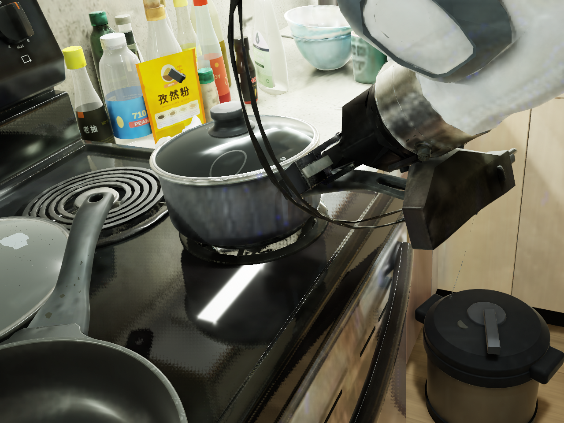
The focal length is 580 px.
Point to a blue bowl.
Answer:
[319, 53]

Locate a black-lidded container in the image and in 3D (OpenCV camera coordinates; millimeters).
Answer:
(504, 339), at (518, 297, 1363)

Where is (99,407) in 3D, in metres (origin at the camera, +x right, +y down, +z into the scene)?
(-0.144, 0.155, 0.461)

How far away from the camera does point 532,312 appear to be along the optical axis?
1.442 meters

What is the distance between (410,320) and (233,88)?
0.755 meters

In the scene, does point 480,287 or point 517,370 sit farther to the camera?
point 480,287

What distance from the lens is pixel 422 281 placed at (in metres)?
1.613

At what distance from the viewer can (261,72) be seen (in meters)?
1.293

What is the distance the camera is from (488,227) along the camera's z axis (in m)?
1.646

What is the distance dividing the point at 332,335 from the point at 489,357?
875 mm

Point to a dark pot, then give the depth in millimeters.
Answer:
(205, 220), 620 millimeters

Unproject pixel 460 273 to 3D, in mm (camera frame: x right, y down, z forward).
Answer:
(538, 187, 1764)

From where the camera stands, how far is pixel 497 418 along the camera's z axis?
141.4cm

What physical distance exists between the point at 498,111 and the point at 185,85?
2.536 feet

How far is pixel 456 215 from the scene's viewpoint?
0.457 meters

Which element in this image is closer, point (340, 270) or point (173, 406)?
point (173, 406)

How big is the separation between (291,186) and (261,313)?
156mm

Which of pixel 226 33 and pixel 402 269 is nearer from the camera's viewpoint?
pixel 402 269

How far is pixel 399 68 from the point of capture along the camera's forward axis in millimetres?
427

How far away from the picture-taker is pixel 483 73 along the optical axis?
366mm
